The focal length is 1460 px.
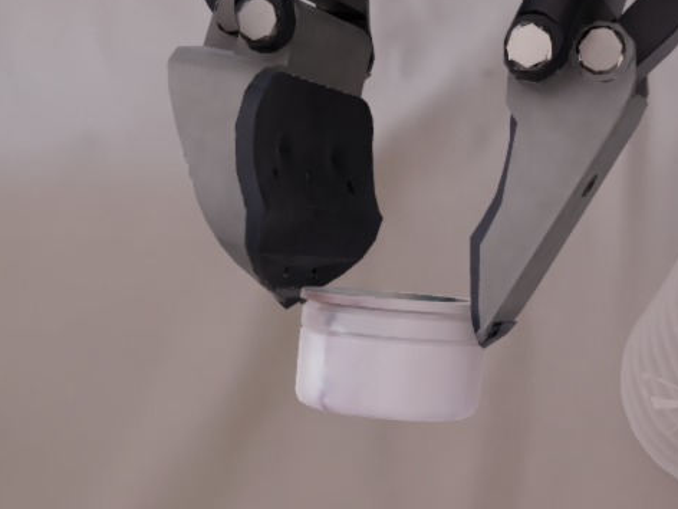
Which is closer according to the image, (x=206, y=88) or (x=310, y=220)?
(x=206, y=88)

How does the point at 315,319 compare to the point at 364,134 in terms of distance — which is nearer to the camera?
the point at 315,319

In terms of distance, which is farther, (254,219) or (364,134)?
(364,134)

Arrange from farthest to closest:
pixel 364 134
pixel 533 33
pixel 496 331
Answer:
pixel 364 134
pixel 496 331
pixel 533 33

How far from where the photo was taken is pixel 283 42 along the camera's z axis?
0.239 metres

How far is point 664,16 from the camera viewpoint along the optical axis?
233 millimetres

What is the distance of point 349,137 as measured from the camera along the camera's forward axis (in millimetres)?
276

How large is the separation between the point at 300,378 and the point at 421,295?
0.108 feet

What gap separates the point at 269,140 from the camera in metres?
0.240

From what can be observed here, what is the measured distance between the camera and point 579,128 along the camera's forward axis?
233mm

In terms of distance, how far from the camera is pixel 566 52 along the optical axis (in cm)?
22.9

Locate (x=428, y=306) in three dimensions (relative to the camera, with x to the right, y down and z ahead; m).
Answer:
(0.015, 0.008, 0.237)

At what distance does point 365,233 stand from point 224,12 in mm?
53

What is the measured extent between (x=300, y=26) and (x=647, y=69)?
57 millimetres

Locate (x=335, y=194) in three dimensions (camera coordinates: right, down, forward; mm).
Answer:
(-1, -11, 268)

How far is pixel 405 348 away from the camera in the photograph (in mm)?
237

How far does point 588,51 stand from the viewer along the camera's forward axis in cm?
23.1

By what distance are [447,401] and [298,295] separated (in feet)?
0.119

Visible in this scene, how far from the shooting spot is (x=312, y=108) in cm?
25.8

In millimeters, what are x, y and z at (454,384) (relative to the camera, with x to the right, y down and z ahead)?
(19, 21, 241)

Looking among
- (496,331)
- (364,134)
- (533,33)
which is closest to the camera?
(533,33)

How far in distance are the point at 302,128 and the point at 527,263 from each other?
1.88 inches
